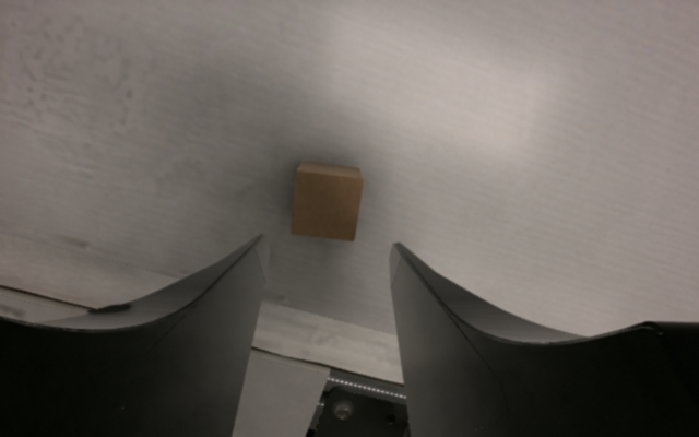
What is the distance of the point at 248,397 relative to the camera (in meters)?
0.212

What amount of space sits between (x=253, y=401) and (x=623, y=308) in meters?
0.221

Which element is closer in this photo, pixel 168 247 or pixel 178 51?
pixel 178 51

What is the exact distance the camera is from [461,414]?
70 millimetres

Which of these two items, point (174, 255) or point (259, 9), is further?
point (174, 255)

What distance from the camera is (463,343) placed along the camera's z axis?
69 mm

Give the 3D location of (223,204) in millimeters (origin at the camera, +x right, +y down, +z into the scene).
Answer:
(-65, -7, 189)

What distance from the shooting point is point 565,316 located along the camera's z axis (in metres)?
0.213

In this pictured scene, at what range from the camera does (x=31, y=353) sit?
0.122 ft

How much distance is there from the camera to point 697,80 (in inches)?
6.90

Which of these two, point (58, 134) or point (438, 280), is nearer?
point (438, 280)

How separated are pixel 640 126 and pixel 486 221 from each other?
0.283 ft

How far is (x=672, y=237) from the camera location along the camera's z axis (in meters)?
0.200

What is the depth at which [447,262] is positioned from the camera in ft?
0.660

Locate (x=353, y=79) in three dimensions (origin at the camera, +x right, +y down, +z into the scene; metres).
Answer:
(0.002, -0.065, 0.172)

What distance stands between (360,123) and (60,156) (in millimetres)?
148

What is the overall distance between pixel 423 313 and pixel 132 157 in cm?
16.1
